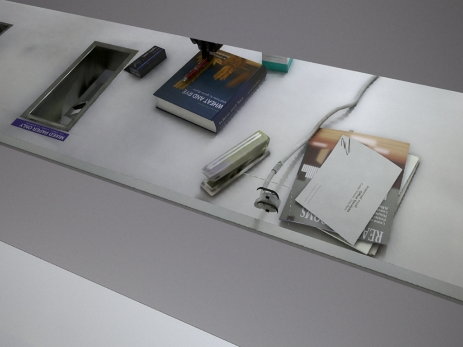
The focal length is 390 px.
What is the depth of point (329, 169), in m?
0.839
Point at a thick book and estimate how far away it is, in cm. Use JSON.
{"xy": [206, 98], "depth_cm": 97.1}
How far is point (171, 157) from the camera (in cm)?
92.7
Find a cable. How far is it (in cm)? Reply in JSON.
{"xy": [283, 160], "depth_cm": 81.6}
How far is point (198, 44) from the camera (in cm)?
101.5
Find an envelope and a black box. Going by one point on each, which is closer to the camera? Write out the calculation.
Envelope: pixel (347, 214), depth: about 77.1 cm
Black box: pixel (158, 55), depth: about 111.6 cm
Compare the depths: 77.1 < 111.6
Closer to the camera: envelope
